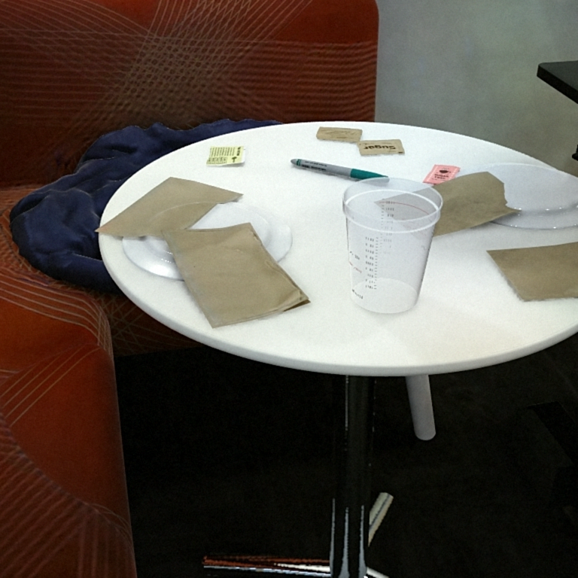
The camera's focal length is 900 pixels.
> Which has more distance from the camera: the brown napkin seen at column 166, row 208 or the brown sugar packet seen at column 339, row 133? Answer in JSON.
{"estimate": "brown sugar packet"}
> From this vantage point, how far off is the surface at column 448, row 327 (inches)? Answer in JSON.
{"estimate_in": 33.7}
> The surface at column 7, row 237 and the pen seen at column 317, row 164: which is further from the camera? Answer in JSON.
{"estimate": "surface at column 7, row 237"}
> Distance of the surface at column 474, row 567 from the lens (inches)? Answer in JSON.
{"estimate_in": 59.7}
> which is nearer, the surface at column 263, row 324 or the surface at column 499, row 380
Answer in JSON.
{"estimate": "surface at column 263, row 324"}
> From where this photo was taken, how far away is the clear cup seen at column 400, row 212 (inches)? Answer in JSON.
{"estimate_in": 35.2}
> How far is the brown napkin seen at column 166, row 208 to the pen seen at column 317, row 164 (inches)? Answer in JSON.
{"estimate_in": 8.7}
